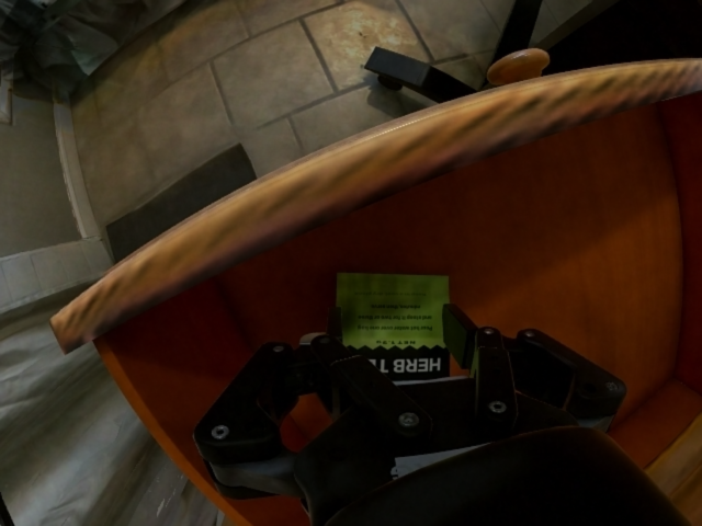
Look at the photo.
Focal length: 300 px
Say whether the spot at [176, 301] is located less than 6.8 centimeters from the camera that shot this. nope
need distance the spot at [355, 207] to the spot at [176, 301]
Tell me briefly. Just about 13.9 centimeters.
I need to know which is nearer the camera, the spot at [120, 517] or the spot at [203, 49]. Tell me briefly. Should be the spot at [120, 517].
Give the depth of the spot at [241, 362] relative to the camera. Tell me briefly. About 20.7 centimeters from the camera.
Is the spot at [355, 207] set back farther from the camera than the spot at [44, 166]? nope
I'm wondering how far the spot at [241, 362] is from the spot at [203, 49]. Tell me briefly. I'd say 100.4 centimeters.
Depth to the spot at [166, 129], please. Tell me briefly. It's about 78.2 centimeters away.
